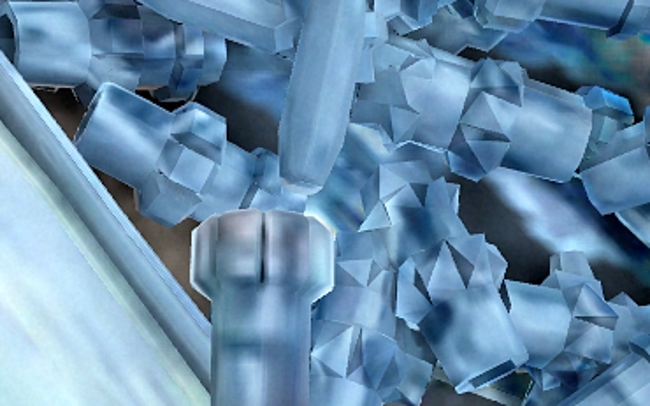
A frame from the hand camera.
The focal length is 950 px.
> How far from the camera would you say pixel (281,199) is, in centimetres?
I'd say 17.6cm.
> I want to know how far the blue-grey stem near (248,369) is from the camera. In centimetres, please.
I'd estimate 11.0cm.
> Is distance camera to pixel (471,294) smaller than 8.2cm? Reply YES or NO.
NO
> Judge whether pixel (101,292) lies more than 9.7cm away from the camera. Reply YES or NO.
YES
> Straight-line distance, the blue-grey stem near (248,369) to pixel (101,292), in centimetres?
About 6.7cm.
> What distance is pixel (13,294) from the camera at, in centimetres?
Approximately 16.7cm.
